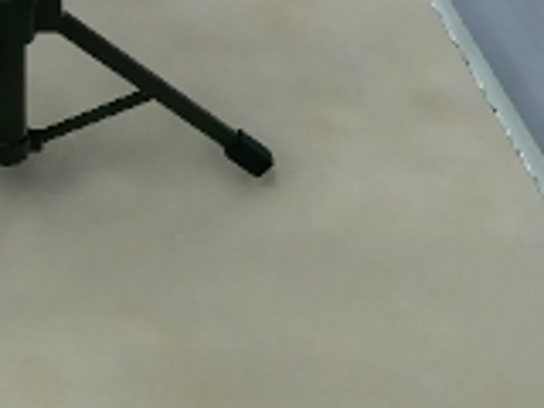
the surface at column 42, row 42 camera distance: 467 mm
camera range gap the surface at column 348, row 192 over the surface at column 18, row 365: 84 mm
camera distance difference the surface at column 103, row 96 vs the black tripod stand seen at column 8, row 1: 101 mm
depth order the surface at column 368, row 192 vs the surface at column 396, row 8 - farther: the surface at column 396, row 8
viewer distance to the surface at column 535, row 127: 531 mm
